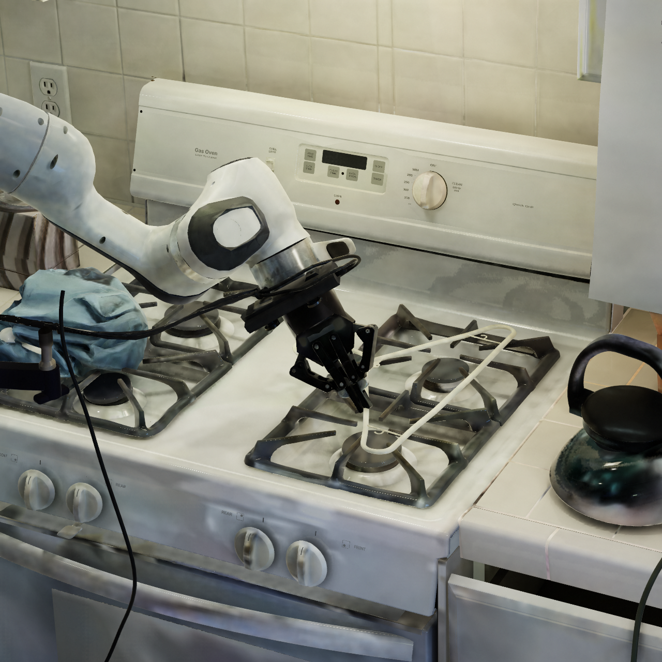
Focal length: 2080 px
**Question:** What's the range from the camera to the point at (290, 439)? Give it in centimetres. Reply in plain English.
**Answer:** The estimated depth of the point at (290, 439) from the camera is 265 cm.

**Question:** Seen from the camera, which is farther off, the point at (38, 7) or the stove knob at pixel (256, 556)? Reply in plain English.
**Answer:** Comparing the stove knob at pixel (256, 556) and the point at (38, 7), the more distant object is the point at (38, 7).

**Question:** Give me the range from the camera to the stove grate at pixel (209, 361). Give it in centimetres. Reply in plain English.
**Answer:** Looking through the camera, the stove grate at pixel (209, 361) is about 287 cm away.

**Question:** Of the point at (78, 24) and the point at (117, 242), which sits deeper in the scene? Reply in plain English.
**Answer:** Given the point at (78, 24) and the point at (117, 242), the farther one from the lens is the point at (78, 24).

